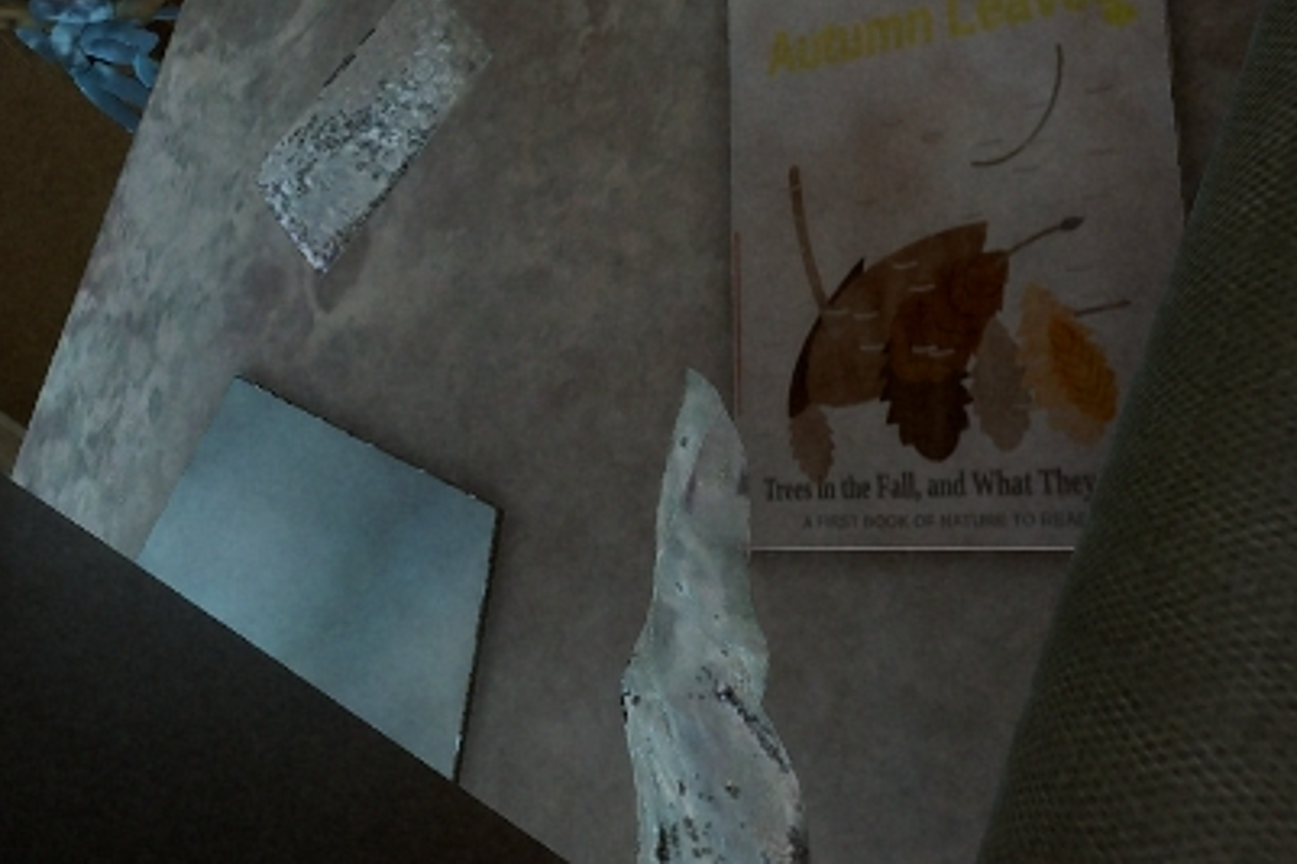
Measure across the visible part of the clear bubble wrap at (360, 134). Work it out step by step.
Actual size ≈ 12.6 cm
Endpoints: (284, 228), (462, 11)
Apparent size = √((462 − 284)² + (228 − 11)²) = 281 px
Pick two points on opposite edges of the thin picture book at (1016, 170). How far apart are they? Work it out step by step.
Actual size ≈ 14.9 cm
Endpoints: (731, 174), (1183, 168)
Apparent size = √((1183 − 731)² + (174 − 168)²) = 452 px
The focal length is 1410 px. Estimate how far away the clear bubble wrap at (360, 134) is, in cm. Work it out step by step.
Distance from the camera = focal length × actual size ÷ apparent size = 1410 × 12.6 ÷ 281 = 63.2 cm
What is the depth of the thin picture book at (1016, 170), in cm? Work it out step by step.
Distance from the camera = focal length × actual size ÷ apparent size = 1410 × 14.9 ÷ 452 = 46.5 cm
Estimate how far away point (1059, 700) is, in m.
0.302
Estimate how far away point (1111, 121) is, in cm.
42.3
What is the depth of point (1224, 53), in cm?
41.4
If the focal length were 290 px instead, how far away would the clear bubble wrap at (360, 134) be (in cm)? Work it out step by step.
Distance from the camera = focal length × actual size ÷ apparent size = 290 × 12.6 ÷ 281 = 13.0 cm
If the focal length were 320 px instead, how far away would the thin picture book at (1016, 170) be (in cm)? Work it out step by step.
Distance from the camera = focal length × actual size ÷ apparent size = 320 × 14.9 ÷ 452 = 10.5 cm
